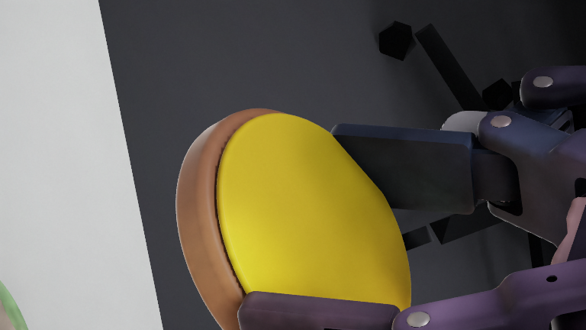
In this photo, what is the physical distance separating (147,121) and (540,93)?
192.4cm

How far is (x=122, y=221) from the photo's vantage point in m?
0.734

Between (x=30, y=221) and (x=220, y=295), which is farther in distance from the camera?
(x=30, y=221)

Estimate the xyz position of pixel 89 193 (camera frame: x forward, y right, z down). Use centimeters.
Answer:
(72.2, -7.2, 1.0)

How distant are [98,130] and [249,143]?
264mm

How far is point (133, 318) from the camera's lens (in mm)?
718

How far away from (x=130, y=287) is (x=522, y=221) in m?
0.248

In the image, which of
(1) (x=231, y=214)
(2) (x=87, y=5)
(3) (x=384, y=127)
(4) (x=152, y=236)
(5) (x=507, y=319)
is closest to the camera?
(5) (x=507, y=319)

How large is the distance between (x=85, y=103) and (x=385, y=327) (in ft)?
1.025

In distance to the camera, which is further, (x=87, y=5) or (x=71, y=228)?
(x=87, y=5)

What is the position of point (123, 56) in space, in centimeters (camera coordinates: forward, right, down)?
(242.3, -20.1, -12.9)

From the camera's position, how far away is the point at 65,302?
68.4cm

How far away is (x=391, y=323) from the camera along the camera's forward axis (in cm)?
45.0

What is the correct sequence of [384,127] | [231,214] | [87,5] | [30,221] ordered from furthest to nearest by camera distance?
[87,5] → [30,221] → [384,127] → [231,214]

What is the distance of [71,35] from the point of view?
75.0 centimetres

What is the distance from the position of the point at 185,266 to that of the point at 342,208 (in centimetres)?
187.8

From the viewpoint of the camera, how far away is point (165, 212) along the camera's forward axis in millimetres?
2377

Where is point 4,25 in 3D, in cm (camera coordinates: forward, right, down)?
(71.2, -10.1, -4.9)

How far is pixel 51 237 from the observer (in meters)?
0.691

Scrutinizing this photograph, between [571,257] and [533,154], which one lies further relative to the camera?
[533,154]

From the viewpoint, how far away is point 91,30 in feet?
2.506

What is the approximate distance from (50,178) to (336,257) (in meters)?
0.232

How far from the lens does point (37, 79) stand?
71.8 cm
